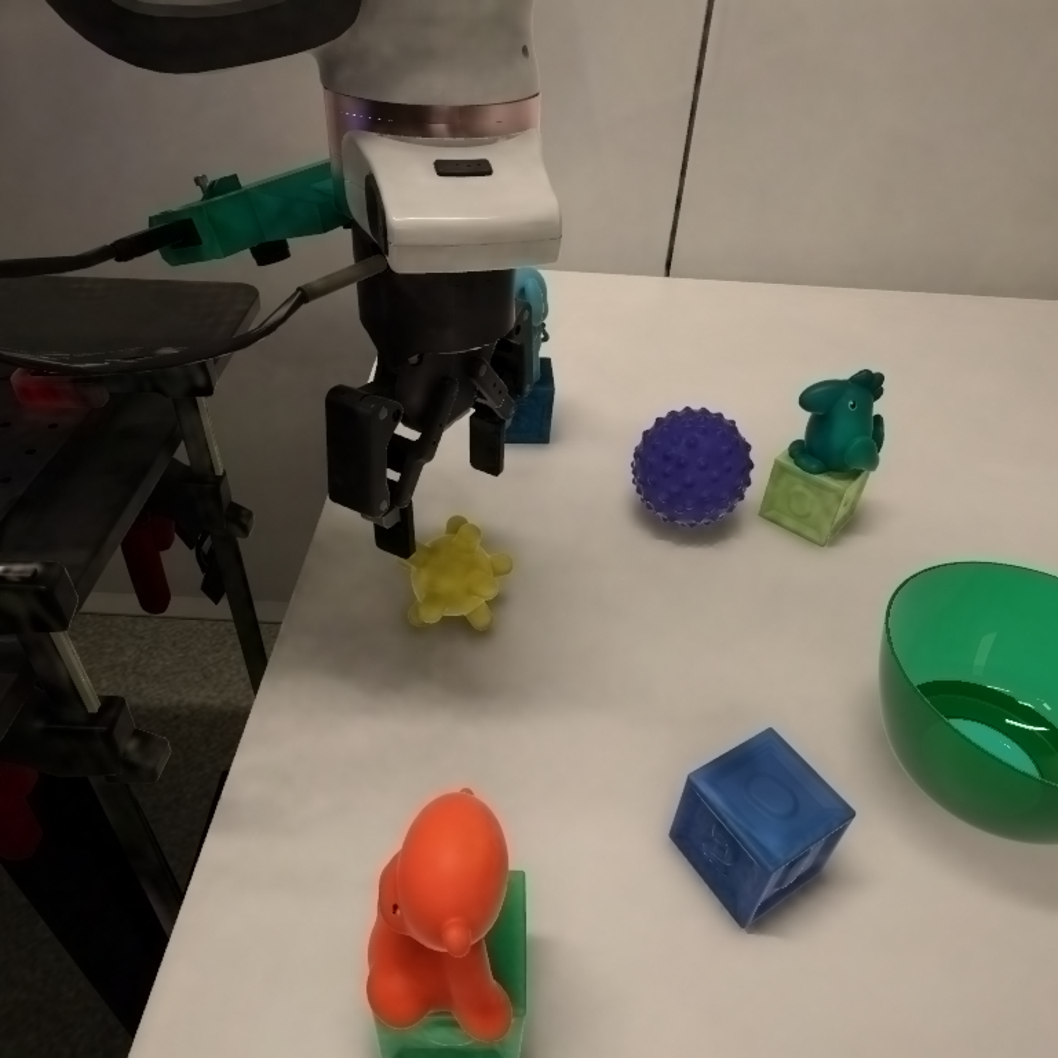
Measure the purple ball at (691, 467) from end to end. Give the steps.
Actual span ~ 8.4 cm
Opposite edges: (683, 526), (701, 408)
Span in the image = sqrt((701 - 683)**2 + (526 - 408)**2) = 119 px
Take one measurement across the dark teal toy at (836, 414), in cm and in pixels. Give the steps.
Actual span ~ 6.6 cm
Opposite edges: (836, 379), (836, 472)
Span in the image = 472 - 379 = 93 px
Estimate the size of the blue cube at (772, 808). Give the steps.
Actual span ~ 7.4 cm
Opposite edges: (695, 869), (818, 773)
Span in the image = sqrt((818 - 695)**2 + (869 - 773)**2) = 156 px
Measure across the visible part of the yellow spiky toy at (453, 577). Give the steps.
Actual span ~ 6.4 cm
Opposite edges: (451, 615), (457, 515)
Span in the image = sqrt((457 - 451)**2 + (615 - 515)**2) = 100 px
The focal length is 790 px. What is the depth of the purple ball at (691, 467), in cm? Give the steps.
Distance = focal length * actual span / span in the image = 790 * 8.4 / 119 = 55.8 cm
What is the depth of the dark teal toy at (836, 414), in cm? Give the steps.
Distance = focal length * actual span / span in the image = 790 * 6.6 / 93 = 56.1 cm
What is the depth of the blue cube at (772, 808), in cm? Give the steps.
Distance = focal length * actual span / span in the image = 790 * 7.4 / 156 = 37.5 cm
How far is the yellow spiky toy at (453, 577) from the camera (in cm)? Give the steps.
Distance = focal length * actual span / span in the image = 790 * 6.4 / 100 = 50.6 cm
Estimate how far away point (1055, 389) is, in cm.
78.8
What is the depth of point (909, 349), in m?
0.842
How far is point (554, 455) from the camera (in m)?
0.648
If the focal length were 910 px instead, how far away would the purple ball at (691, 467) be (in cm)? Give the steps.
Distance = focal length * actual span / span in the image = 910 * 8.4 / 119 = 64.2 cm
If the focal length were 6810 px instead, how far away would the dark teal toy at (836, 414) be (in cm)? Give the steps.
Distance = focal length * actual span / span in the image = 6810 * 6.6 / 93 = 483.3 cm
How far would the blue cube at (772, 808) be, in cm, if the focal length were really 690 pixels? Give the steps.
Distance = focal length * actual span / span in the image = 690 * 7.4 / 156 = 32.7 cm
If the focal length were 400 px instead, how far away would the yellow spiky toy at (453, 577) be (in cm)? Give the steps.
Distance = focal length * actual span / span in the image = 400 * 6.4 / 100 = 25.6 cm
